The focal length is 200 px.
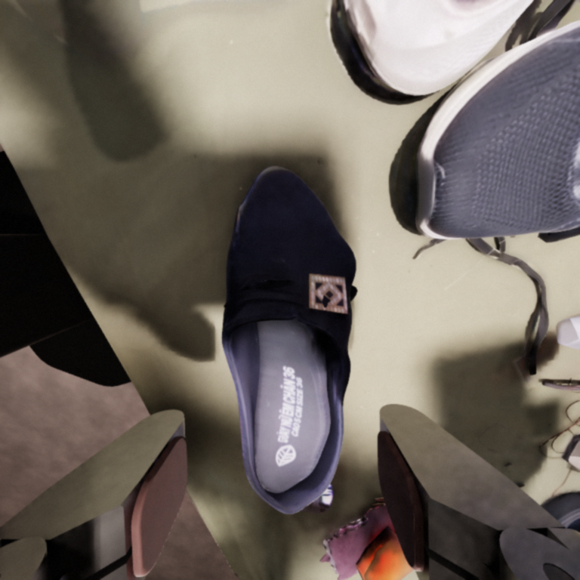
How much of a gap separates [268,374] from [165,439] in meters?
0.072

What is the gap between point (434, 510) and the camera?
0.183 ft

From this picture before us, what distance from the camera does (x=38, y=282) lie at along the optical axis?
26.4 cm

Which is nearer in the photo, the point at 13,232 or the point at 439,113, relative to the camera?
the point at 439,113

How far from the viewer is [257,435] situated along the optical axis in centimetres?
14.0

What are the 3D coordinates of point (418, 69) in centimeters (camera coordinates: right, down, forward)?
(6.4, -11.0, 9.9)

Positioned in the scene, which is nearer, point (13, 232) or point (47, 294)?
point (47, 294)

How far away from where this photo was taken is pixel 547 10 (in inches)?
3.81

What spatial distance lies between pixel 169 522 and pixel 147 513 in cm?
2.1

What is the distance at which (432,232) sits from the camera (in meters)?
0.130

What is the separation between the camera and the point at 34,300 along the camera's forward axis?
25.5cm

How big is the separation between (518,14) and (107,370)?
0.765 metres

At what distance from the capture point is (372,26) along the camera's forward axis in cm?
9.1

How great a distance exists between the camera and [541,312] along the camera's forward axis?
16.9 centimetres

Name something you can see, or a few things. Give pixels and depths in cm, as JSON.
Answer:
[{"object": "navy blue slipper", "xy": [310, 365], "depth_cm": 14.5}, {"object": "pink cloth", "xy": [364, 532], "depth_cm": 24.2}]

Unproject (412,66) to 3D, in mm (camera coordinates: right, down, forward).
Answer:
(61, -111, 98)

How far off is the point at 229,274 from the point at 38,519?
0.108 meters

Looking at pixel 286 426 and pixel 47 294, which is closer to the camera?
pixel 286 426
